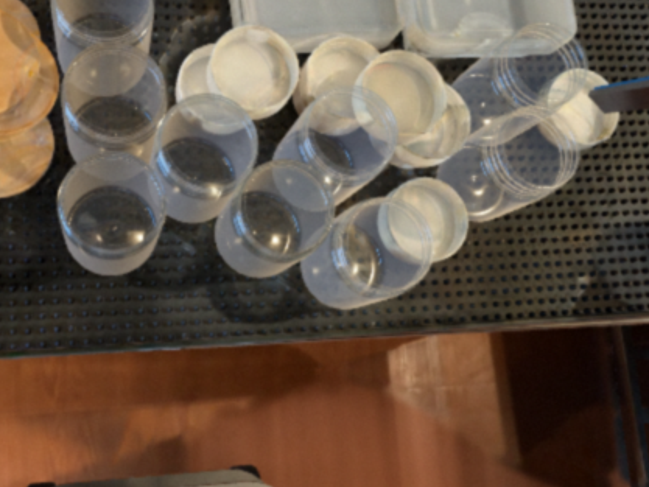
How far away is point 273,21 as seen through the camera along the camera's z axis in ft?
1.755

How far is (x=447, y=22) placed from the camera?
587 millimetres

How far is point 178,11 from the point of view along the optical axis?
1.831 feet

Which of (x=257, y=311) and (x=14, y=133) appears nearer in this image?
(x=14, y=133)

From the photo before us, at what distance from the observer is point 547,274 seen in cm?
60.2

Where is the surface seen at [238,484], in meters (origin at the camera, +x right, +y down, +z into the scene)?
(-0.116, 0.327, 1.044)

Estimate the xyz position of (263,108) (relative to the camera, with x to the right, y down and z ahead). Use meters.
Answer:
(-0.041, -0.091, 0.513)

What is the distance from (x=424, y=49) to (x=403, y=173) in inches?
3.64

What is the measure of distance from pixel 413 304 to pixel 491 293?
0.063 metres

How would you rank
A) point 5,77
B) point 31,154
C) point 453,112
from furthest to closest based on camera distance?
point 453,112, point 31,154, point 5,77

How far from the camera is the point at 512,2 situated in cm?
60.8

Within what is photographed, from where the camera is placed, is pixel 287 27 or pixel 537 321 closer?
pixel 287 27

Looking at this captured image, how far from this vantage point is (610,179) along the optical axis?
0.629 metres

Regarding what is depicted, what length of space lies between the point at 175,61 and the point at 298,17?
0.094 metres

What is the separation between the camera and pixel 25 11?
50.3 cm

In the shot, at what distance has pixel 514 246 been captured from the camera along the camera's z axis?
60.0 centimetres

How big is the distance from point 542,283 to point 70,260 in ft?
1.142
